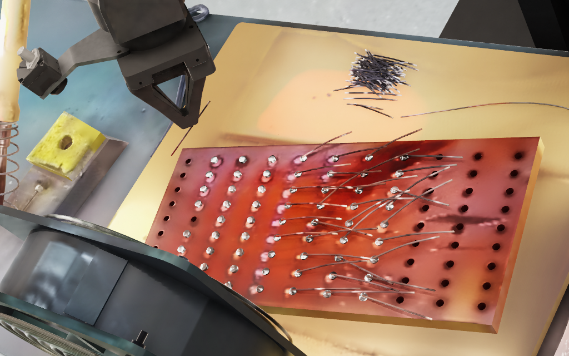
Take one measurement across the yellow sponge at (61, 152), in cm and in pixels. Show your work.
True span ≈ 6.2 cm
Edges: (48, 170), (85, 122)
Span in the image = √((85 - 48)² + (170 - 122)²) = 61 px
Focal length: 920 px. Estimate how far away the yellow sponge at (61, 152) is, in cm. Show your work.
Distance from the camera = focal length · true span / span in the image = 920 · 6.2 / 61 = 93.5 cm
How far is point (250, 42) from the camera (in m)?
0.938
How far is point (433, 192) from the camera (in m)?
0.675
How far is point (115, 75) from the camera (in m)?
1.028
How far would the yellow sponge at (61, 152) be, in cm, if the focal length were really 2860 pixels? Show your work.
Distance from the camera = focal length · true span / span in the image = 2860 · 6.2 / 61 = 290.7 cm
